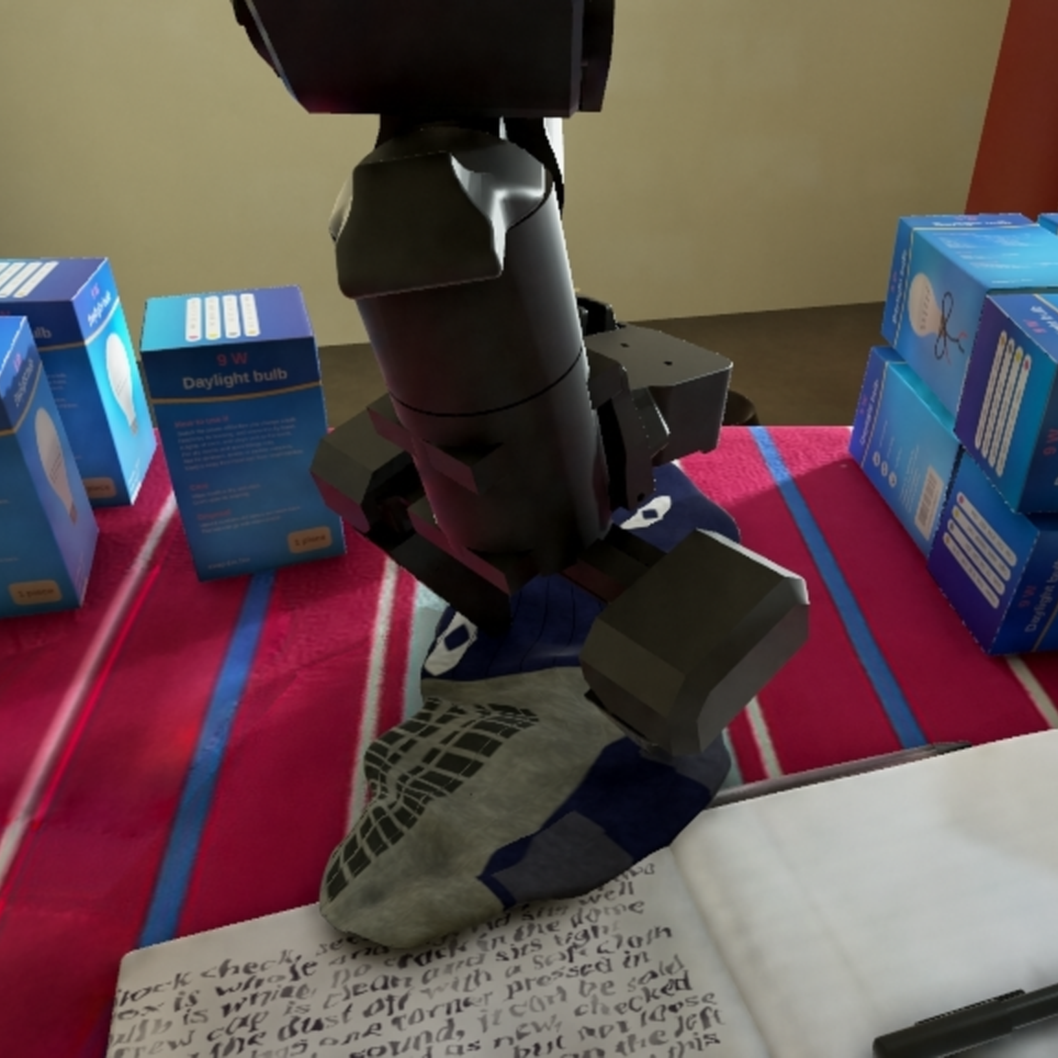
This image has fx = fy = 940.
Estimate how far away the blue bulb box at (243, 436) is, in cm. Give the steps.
True size ≈ 13.0 cm
Edge pixels: (218, 292), (267, 571)
Size in pixels = √((267 - 218)² + (571 - 292)²) = 283 px
Distance from the camera = focal length × true size / size in pixels = 940 × 13.0 / 283 = 43.2 cm
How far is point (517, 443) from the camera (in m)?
0.255
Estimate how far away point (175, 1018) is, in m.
0.264
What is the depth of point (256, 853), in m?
0.317
